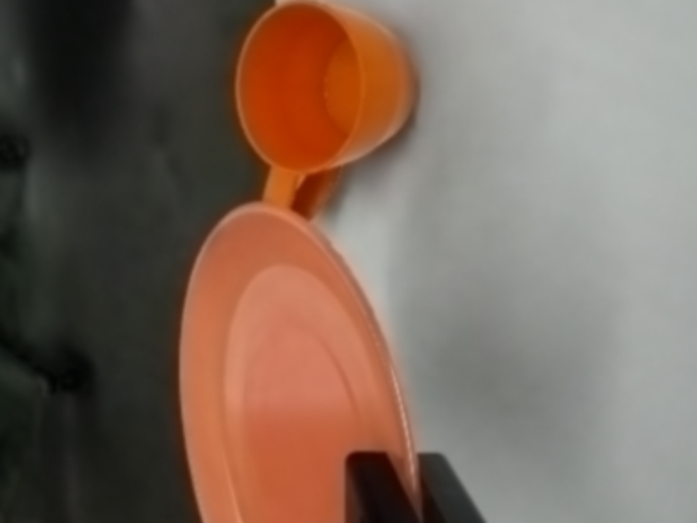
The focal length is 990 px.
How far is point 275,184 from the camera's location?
1.121 ft

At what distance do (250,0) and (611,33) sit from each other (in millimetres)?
1131

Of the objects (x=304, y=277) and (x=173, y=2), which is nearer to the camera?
(x=304, y=277)

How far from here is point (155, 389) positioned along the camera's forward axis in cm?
162.4

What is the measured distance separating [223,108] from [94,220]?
0.372m

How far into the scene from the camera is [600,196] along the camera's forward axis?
1.013 ft

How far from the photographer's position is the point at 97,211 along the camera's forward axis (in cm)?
165.3

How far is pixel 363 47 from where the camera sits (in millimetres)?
310

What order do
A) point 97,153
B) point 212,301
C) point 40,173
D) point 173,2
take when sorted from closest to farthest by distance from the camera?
point 212,301 → point 173,2 → point 97,153 → point 40,173

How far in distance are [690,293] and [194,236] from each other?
126.0 cm

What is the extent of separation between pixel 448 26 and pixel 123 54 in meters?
1.306

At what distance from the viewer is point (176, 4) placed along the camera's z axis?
57.61 inches

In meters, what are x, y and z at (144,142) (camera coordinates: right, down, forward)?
(-0.323, -0.188, 1.552)

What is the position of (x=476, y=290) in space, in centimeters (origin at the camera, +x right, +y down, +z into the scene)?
(4.3, 1.0, 34.0)

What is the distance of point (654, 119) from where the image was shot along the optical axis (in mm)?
296

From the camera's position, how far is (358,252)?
0.369 metres

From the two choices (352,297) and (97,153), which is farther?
(97,153)

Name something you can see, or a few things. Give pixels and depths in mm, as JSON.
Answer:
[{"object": "orange mug", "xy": [315, 56], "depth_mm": 356}]
